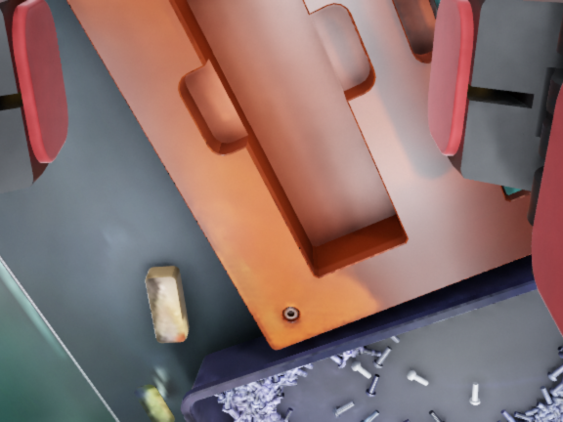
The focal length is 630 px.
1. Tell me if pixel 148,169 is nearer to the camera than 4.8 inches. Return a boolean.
false
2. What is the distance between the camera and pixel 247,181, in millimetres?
248 millimetres
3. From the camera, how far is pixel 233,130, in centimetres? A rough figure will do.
25 centimetres
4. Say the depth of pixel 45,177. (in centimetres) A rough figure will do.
28 centimetres
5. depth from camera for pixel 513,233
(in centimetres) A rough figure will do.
26 centimetres
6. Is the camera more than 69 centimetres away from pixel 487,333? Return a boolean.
false
